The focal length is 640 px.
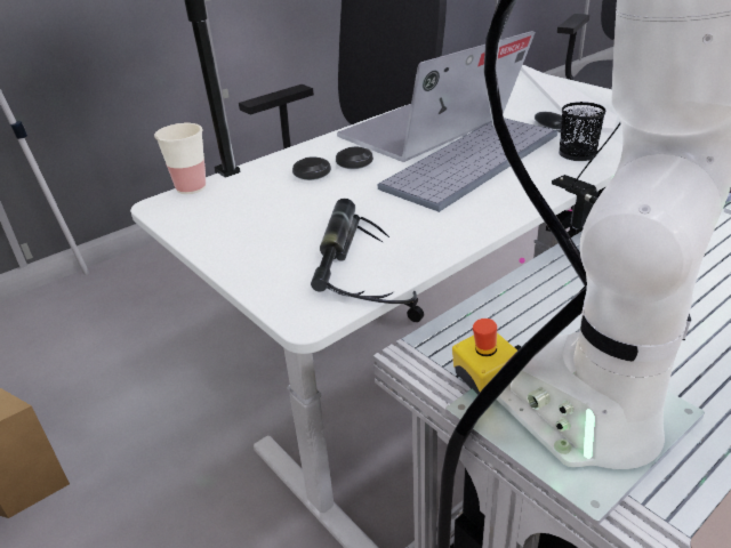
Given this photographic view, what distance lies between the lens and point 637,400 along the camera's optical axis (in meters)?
0.745

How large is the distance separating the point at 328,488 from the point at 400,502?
0.216 meters

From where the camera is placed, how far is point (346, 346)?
84.63 inches

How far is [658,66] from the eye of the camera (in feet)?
1.793

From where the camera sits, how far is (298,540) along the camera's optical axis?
1.561m

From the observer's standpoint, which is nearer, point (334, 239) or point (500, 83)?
point (334, 239)

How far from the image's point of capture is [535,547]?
0.971 m

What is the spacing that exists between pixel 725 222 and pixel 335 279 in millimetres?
837

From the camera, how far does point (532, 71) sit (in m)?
1.794

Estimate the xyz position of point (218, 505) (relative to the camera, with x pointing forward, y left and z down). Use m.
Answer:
(1.657, 0.380, 0.599)

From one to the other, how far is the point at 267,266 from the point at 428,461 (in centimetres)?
42.1

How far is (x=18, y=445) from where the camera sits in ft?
5.224

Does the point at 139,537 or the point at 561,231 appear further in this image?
the point at 139,537

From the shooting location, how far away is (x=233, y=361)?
2119 mm

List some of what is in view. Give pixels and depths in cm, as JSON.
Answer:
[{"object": "paper cup", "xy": [189, 148], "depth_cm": 123.7}, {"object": "keyboard", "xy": [462, 169], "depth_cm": 129.1}, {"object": "mesh cup", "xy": [578, 154], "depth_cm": 134.6}, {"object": "black cylindrical gadget", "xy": [345, 230], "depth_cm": 108.5}]

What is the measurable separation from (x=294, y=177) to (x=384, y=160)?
200 mm

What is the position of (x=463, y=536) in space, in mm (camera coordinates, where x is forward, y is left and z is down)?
(1197, -183, 490)
